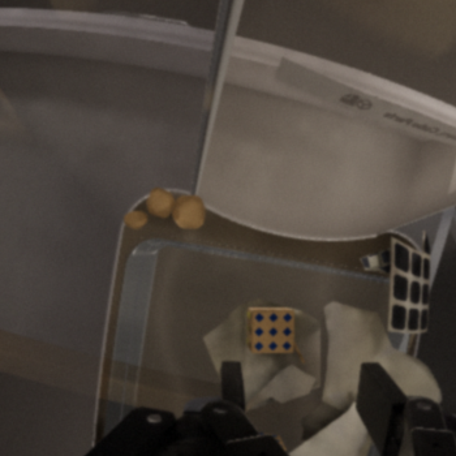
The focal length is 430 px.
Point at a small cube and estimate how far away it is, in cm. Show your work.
Pixel: (274, 327)
Opposite edges: (247, 330), (294, 330)
Size in the image = 294 − 247 = 47 px
True size ≈ 3.1 cm
Depth = focal length × true size / size in the image = 430 × 3.1 / 47 = 28.4 cm
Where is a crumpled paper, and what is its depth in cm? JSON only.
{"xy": [291, 378], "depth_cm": 30.8}
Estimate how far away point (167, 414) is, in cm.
11.4
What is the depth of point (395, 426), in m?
0.126
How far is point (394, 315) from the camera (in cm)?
27.8
